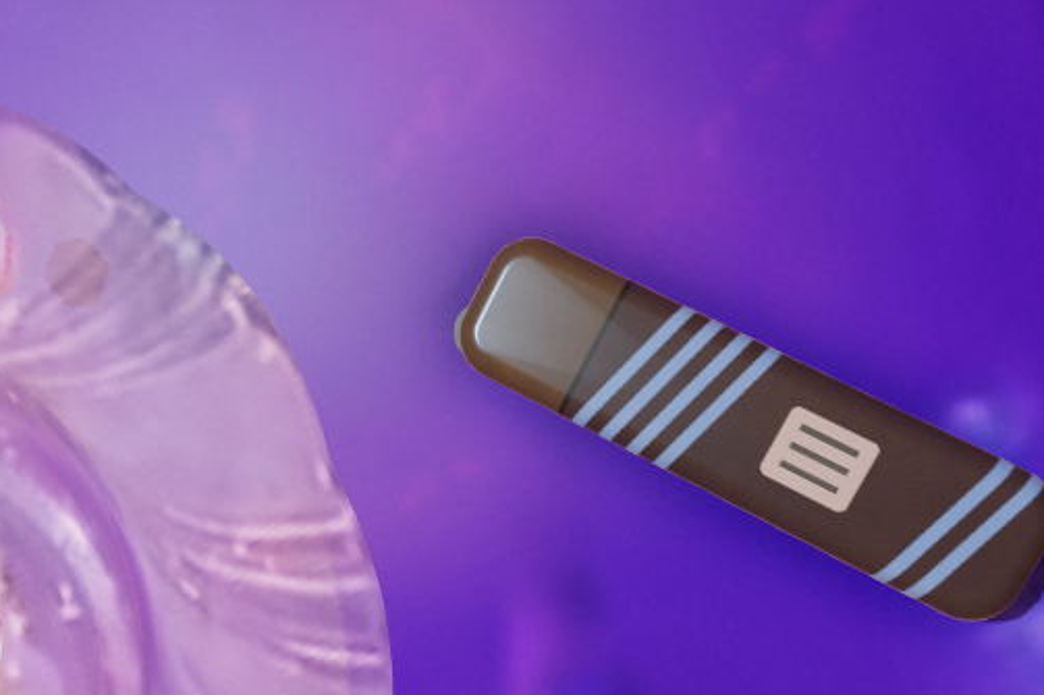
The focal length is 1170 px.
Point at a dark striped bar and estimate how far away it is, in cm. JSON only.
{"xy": [584, 312], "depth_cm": 16.2}
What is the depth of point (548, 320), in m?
0.16
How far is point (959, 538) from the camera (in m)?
0.15
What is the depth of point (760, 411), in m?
0.16
